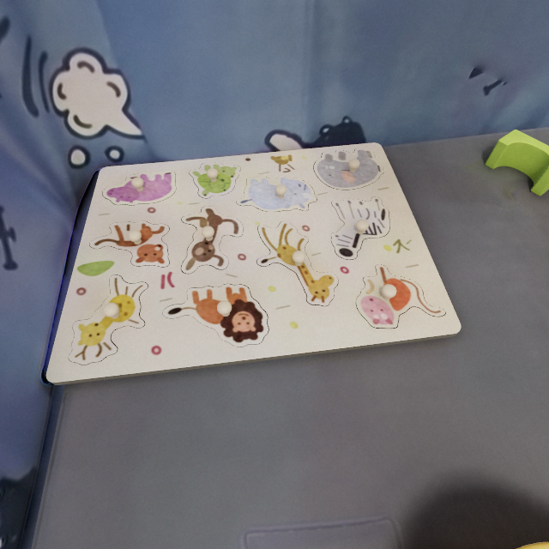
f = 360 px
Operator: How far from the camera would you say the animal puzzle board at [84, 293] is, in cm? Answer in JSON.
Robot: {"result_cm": 27.1}
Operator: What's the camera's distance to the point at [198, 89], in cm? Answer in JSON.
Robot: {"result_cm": 32.1}
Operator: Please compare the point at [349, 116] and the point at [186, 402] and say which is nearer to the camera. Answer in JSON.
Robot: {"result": "point at [186, 402]"}
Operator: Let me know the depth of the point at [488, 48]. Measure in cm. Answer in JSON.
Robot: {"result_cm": 32.9}
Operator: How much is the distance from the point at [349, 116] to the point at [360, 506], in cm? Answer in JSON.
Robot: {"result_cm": 33.3}
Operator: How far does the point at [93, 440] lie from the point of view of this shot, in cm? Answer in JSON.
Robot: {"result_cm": 21.8}
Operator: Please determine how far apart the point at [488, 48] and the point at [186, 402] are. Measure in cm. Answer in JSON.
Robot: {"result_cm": 39.8}
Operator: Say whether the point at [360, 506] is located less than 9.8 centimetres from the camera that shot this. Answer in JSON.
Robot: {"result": false}
